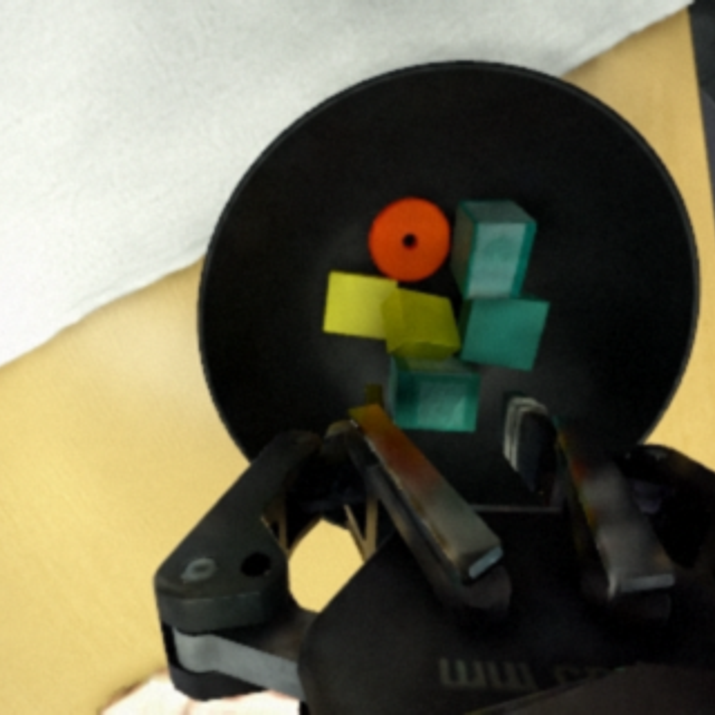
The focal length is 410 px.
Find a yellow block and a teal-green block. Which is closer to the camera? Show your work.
Yellow block: at (363, 311), depth ≈ 19.4 cm
Teal-green block: at (497, 267), depth ≈ 15.8 cm
Comparison: 15.8 < 19.4
Answer: teal-green block
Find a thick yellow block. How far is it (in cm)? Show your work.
Position in the image: (432, 325)
Endpoints: (414, 290), (426, 359)
Size in the image = √((426 - 414)² + (359 - 290)²) = 70 px
Actual size ≈ 3.1 cm
Depth = focal length × actual size / size in the image = 410 × 3.1 / 70 = 18.2 cm
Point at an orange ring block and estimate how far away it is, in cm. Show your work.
Position in the image: (436, 229)
Endpoints: (369, 240), (450, 240)
Size in the image = 450 - 369 = 81 px
Actual size ≈ 3.6 cm
Depth = focal length × actual size / size in the image = 410 × 3.6 / 81 = 18.2 cm
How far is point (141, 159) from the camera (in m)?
0.19
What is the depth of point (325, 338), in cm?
20.8
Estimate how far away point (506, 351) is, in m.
0.18
